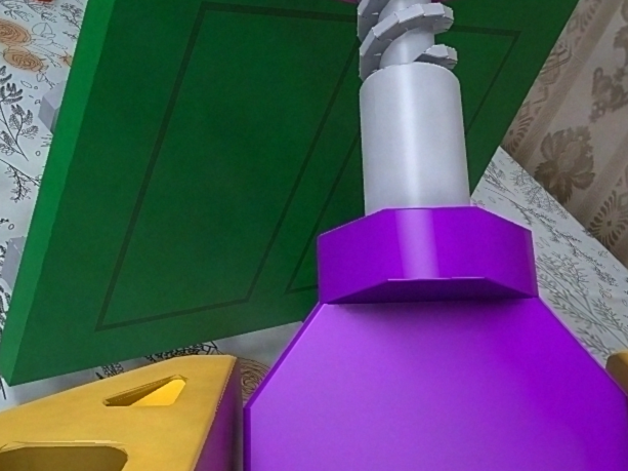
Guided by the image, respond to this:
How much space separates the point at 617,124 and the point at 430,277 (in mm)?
749

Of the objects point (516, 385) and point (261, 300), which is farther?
point (261, 300)

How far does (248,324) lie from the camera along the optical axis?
0.448m

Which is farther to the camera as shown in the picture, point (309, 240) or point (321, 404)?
point (309, 240)

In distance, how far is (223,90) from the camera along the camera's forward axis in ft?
1.113

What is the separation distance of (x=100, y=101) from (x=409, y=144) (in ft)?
0.769

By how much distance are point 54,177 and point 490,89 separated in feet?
0.726

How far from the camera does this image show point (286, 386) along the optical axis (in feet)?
0.266

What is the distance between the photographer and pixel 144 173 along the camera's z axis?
0.341 meters

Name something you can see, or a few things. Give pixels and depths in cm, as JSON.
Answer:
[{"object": "wing screw", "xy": [399, 382], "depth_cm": 8.1}]

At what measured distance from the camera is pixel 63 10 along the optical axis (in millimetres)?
736

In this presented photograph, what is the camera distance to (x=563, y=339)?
3.25 inches

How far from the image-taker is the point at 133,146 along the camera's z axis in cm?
32.9

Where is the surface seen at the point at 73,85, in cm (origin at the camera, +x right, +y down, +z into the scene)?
(-7.9, -4.9, 30.9)

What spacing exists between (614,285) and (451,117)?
25.73 inches

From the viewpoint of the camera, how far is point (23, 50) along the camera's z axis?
656mm

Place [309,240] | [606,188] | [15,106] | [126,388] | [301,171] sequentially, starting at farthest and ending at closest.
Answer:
1. [606,188]
2. [15,106]
3. [309,240]
4. [301,171]
5. [126,388]

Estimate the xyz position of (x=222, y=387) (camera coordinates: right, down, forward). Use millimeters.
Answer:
(-7, 12, 76)
